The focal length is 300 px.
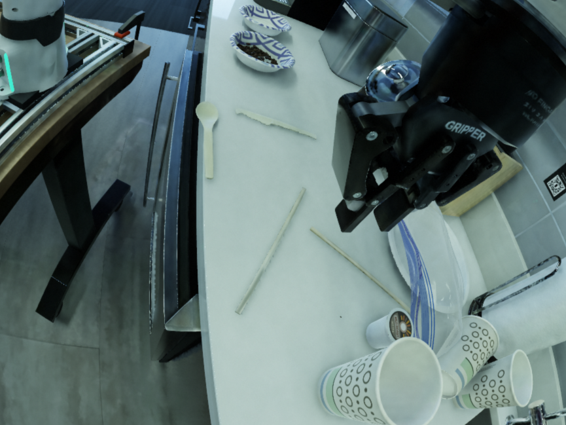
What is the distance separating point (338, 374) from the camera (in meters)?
0.270

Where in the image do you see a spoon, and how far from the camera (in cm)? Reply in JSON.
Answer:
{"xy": [206, 108], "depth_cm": 43.9}

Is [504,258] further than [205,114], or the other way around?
[504,258]

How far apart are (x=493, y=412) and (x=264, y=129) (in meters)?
0.692

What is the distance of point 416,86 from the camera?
12.8 cm

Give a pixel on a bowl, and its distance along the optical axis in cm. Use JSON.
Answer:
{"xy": [259, 14], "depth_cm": 72.1}

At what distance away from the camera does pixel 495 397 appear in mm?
286

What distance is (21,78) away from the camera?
0.327 meters

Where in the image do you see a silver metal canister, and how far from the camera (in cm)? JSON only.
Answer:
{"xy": [349, 58], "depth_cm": 68.4}

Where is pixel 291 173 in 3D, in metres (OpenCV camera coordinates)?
(0.013, -0.060, 0.452)

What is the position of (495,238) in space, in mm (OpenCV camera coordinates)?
(468, 60, 542)

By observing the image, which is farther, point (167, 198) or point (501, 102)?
point (167, 198)

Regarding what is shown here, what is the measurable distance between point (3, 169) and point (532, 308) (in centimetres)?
85.8

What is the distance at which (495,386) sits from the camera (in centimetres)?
29.1

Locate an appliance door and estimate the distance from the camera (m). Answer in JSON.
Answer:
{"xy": [169, 207], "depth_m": 0.390}

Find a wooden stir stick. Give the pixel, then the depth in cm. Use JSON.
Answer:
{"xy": [341, 253], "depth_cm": 40.9}

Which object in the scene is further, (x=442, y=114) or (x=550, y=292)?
(x=550, y=292)

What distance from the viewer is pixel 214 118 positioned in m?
0.436

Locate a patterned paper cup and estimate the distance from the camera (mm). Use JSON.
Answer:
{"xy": [393, 388], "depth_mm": 270}

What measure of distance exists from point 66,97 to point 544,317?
897 millimetres

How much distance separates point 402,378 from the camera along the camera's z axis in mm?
266

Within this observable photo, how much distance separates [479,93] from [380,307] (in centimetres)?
34.8

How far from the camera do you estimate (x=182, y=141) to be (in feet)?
1.557
